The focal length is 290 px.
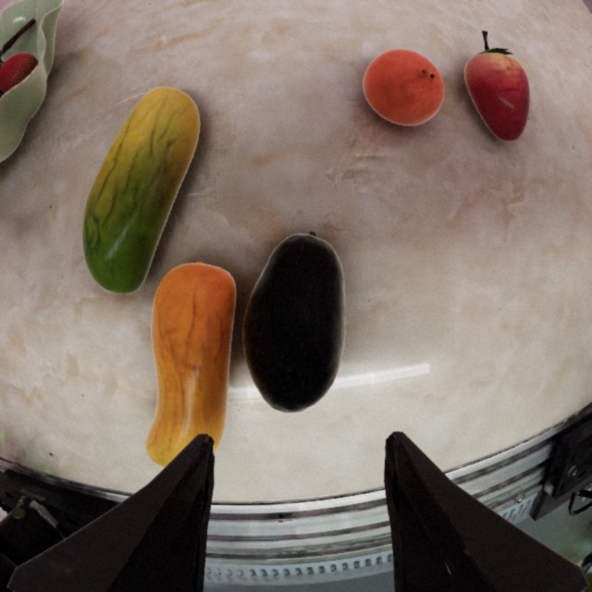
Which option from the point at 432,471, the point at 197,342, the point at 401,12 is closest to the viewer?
the point at 432,471

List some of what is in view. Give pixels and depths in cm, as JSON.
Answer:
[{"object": "orange yellow elongated fruit", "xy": [206, 325], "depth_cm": 12.9}, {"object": "dark avocado", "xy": [291, 376], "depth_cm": 12.5}, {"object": "red yellow strawberry", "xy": [497, 84], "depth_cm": 12.3}, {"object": "green yellow elongated fruit", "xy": [138, 190], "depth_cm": 12.5}]

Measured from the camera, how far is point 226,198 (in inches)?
6.38

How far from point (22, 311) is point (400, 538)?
28.1cm

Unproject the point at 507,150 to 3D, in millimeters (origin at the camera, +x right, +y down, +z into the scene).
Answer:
(158, -109, 161)

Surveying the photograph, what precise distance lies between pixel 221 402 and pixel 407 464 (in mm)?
100

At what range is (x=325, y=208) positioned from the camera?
16.3 centimetres

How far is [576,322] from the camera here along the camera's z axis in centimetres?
17.3

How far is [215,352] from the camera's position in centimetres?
13.3

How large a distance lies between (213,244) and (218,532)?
227 mm

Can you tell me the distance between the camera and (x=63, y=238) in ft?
0.53

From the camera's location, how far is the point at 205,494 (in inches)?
3.04

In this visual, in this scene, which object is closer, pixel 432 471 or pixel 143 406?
pixel 432 471

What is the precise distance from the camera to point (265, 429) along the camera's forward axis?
0.17 metres

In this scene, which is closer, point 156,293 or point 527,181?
point 156,293

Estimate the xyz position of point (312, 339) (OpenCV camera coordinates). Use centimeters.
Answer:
(0.7, 1.8, 12.1)

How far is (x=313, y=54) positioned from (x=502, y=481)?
0.38m

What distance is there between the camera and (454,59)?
15.4 cm
